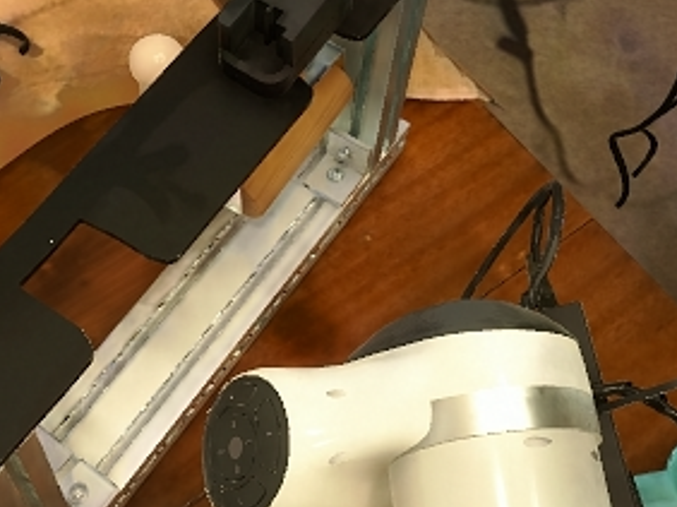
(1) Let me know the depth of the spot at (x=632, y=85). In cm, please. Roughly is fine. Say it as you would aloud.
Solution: one hundred ninety-eight centimetres
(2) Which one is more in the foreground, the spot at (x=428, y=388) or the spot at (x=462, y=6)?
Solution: the spot at (x=428, y=388)
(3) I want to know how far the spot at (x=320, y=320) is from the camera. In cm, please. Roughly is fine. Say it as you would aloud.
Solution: eighty-nine centimetres
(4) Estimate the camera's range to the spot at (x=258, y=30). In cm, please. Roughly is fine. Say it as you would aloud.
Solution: sixty-seven centimetres
